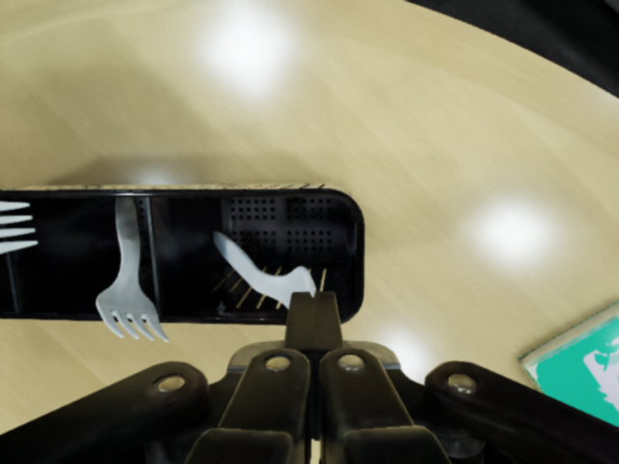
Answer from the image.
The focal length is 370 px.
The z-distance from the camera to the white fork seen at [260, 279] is 5.8 in.
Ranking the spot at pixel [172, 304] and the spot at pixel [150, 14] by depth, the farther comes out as the spot at pixel [150, 14].
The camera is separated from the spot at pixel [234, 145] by 10.4 in.
